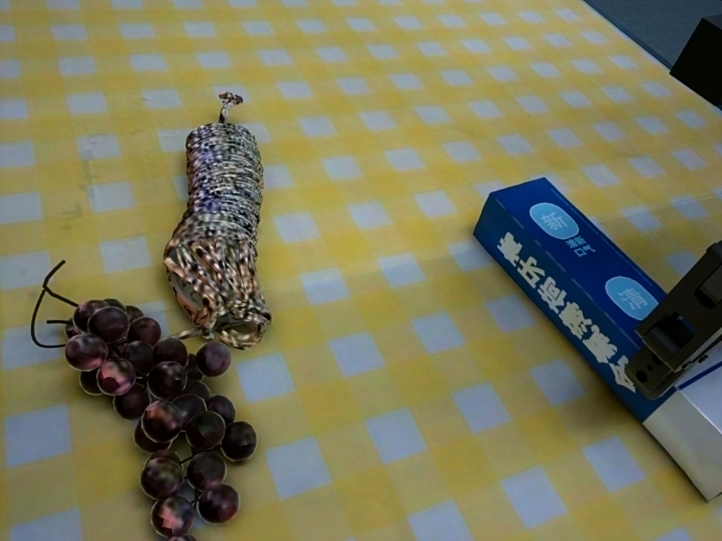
Give the depth of the dark red grapes at pixel (182, 385) relative to the camera. Use a full sentence. The distance from the camera to the dark red grapes at pixel (182, 385) is 287 millimetres.
Find the distance between point (104, 437) and the camera. Tell me briefly. Point (104, 437) lies at roughly 295 millimetres from the camera.
distance from camera to point (331, 112)? Tell me briefly. The distance between the lens and point (331, 112) is 517 millimetres.
How much distance separates the camera from point (645, 365)? Tell me briefly. The depth at point (645, 365) is 299 millimetres.
From where this photo was taken, how far away is point (29, 182)? Tell me briefly. Along the camera's viewing axis, point (29, 182) is 400 millimetres out.
Point (261, 270) — depth? Tell me briefly. The range from the camera to point (261, 270) is 385 millimetres.
Depth of point (580, 72) from the viewer? Tell me briefly. The z-distance from the camera to point (580, 72) is 644 millimetres.
